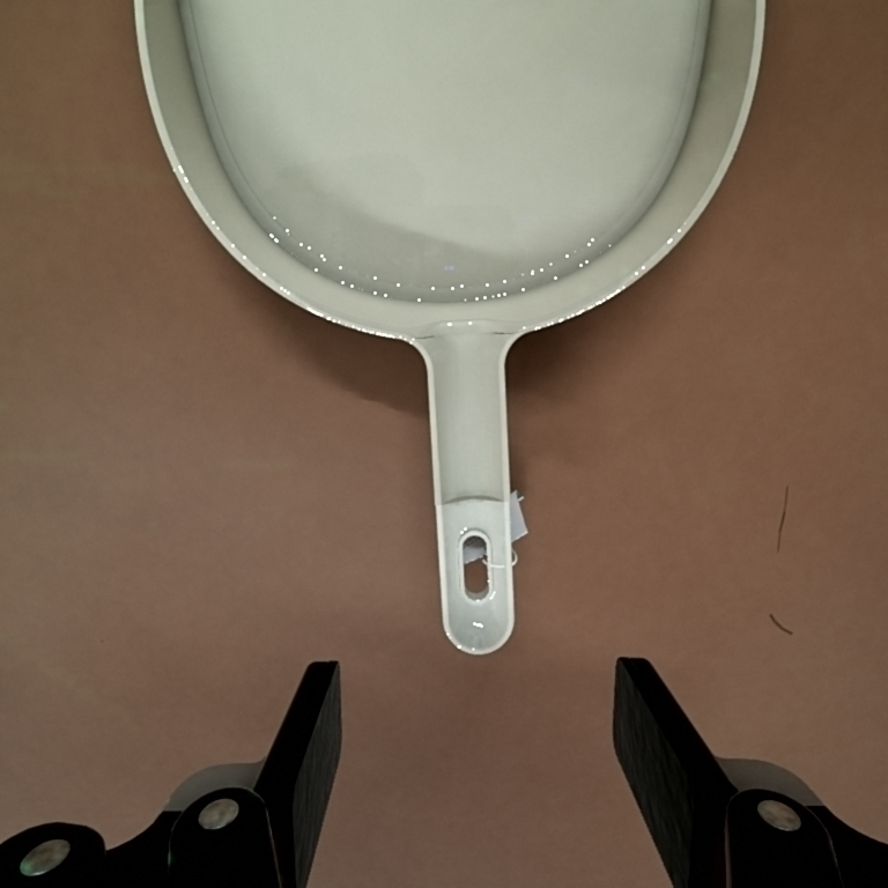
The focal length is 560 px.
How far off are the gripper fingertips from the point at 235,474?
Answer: 8.7 inches
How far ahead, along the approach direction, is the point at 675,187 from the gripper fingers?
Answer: 5.3 inches
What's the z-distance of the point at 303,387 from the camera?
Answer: 11.3 inches
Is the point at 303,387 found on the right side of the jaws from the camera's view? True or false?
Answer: false
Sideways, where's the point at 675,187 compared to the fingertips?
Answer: 3.6 inches right
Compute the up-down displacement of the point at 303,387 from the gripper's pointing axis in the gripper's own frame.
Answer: 2.3 inches up
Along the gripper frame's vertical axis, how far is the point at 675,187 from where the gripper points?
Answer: 5.6 inches up
